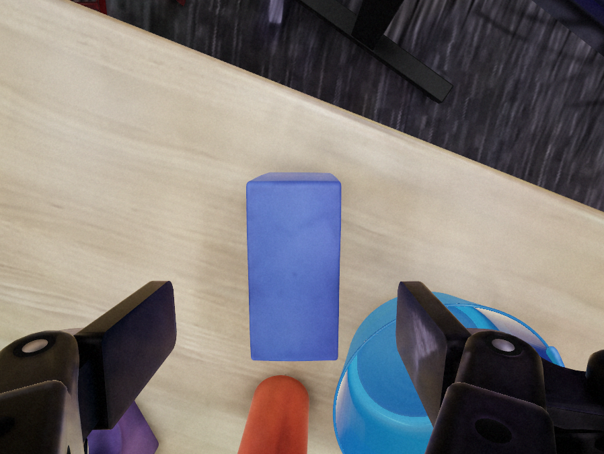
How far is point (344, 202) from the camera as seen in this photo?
0.687 feet

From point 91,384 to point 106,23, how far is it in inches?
7.84

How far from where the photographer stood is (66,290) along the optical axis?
226mm

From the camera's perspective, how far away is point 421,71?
1028mm

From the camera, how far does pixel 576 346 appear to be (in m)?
0.22

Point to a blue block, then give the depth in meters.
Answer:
[295, 236], 0.135 meters

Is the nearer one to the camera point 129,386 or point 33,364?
point 33,364

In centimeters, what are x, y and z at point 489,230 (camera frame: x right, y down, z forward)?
(11.4, 0.2, 21.0)

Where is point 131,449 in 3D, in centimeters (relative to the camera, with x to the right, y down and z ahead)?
(-10.5, 13.7, 22.1)

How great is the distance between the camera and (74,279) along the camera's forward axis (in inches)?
8.82

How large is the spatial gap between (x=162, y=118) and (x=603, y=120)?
1.43m

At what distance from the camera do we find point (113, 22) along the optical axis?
0.19 meters

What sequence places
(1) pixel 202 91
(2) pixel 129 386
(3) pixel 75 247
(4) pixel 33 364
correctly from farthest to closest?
(3) pixel 75 247, (1) pixel 202 91, (2) pixel 129 386, (4) pixel 33 364

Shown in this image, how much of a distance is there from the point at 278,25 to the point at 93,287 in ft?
3.61

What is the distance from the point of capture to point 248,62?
1121 mm

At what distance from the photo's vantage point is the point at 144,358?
0.09m

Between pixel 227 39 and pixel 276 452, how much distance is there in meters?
1.19

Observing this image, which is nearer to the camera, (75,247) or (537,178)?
(75,247)
